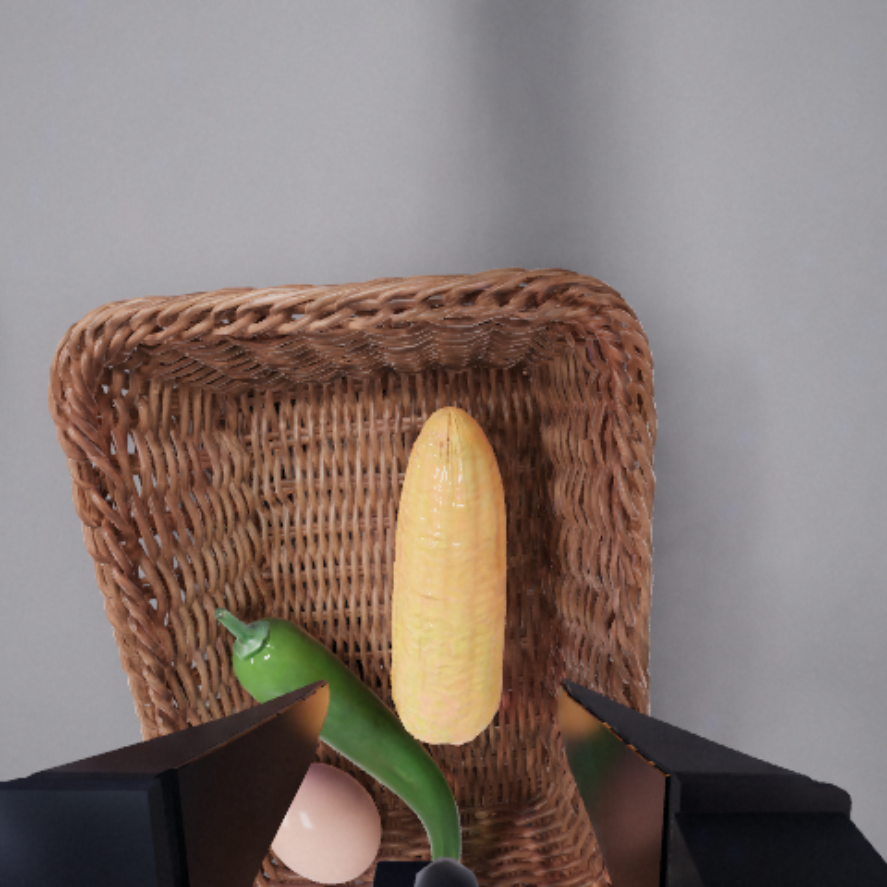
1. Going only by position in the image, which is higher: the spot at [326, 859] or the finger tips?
the finger tips
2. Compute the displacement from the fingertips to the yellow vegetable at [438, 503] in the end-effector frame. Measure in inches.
0.1 inches to the left, then 1.8 inches up, then 1.6 inches forward
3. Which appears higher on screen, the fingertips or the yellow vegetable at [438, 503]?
the yellow vegetable at [438, 503]
